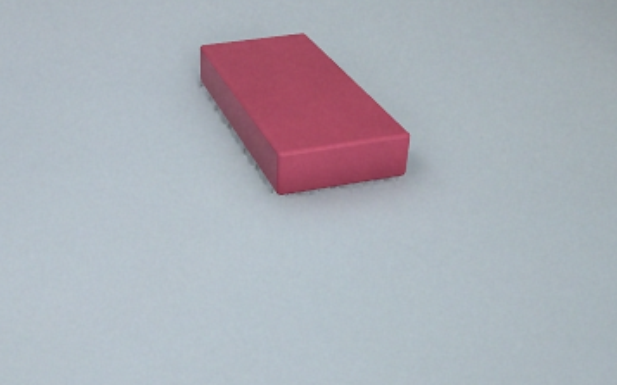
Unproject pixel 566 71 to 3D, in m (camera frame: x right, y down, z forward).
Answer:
(0.048, -0.022, 0.168)

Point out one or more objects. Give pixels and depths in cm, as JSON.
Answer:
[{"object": "pinkish-red domino", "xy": [305, 144], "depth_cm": 12.3}]

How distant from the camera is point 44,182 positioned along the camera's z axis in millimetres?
125

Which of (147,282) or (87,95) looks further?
(87,95)

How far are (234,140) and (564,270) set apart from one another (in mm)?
55

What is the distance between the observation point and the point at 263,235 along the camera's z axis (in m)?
0.12

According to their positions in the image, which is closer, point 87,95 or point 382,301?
point 382,301

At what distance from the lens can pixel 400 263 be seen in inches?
4.38

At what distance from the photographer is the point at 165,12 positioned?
19.2 cm

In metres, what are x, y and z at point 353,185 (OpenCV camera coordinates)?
(0.007, -0.001, 0.128)

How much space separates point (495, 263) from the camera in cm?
11.2

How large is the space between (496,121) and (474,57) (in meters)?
0.03

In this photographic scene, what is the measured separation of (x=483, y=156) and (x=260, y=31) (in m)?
0.07

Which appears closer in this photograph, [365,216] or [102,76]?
[365,216]

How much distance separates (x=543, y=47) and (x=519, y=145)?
0.148 feet

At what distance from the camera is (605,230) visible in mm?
120

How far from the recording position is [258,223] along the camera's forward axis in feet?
0.39

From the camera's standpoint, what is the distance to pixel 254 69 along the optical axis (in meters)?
0.15
